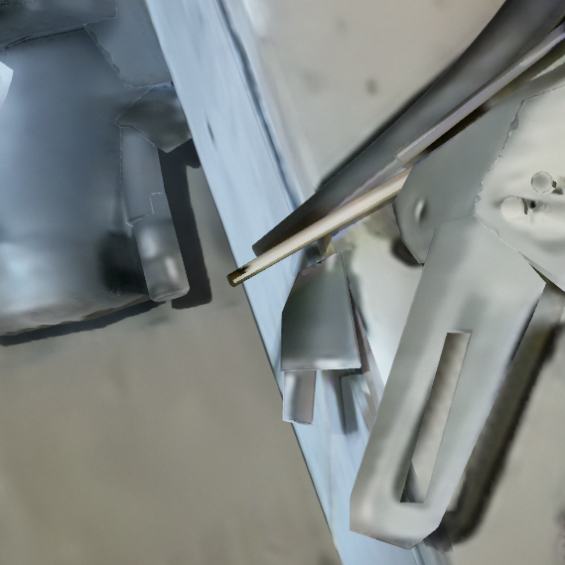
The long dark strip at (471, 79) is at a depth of 28.6 inches.
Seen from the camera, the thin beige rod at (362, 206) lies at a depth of 28.0 inches.
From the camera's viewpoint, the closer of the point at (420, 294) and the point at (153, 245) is the point at (420, 294).
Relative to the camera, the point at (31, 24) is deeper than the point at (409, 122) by 15.7 inches.
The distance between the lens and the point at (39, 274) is 44.1 inches.
